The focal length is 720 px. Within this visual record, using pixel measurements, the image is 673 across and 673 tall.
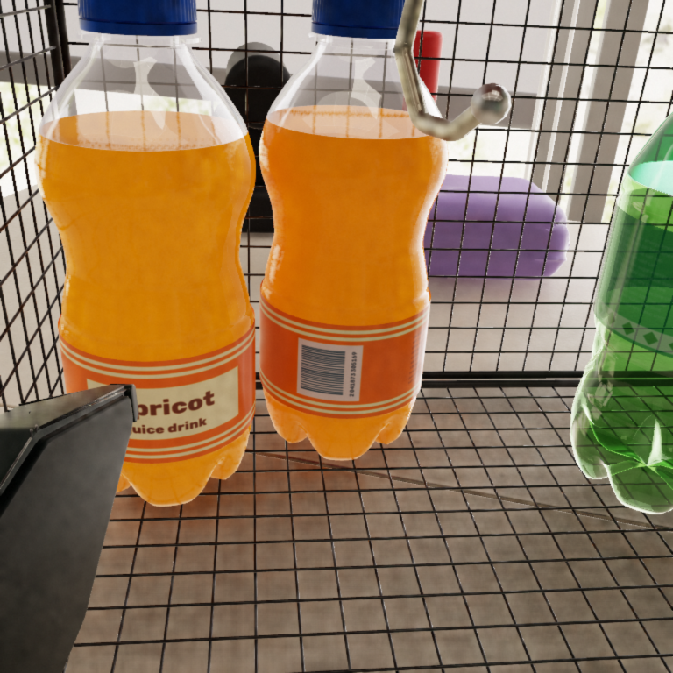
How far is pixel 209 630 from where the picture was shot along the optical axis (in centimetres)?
20.6

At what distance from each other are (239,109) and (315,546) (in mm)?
332

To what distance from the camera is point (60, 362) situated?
1.163 feet

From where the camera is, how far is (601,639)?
0.714 ft

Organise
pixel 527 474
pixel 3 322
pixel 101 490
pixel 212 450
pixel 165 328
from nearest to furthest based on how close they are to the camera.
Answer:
pixel 101 490 < pixel 165 328 < pixel 212 450 < pixel 527 474 < pixel 3 322

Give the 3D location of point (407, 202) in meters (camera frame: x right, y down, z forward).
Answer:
(0.023, -0.042, 0.229)

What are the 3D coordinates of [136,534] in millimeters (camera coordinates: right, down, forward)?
(-69, 68, 248)

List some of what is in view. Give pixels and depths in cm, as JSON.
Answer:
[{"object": "black wire rack", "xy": [498, 384], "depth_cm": 33.7}, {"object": "orange bottle", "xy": [359, 241], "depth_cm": 23.3}]

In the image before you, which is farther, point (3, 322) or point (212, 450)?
point (3, 322)

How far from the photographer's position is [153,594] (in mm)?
224

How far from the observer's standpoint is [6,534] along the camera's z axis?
6.7 cm

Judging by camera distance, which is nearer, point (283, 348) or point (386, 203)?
point (386, 203)

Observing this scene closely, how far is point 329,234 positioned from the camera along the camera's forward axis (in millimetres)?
232

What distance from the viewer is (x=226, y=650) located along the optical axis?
20.7 centimetres

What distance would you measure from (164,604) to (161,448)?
0.047 meters

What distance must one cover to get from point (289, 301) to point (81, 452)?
16.5 centimetres

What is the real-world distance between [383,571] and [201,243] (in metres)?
0.121

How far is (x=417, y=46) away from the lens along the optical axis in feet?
1.491
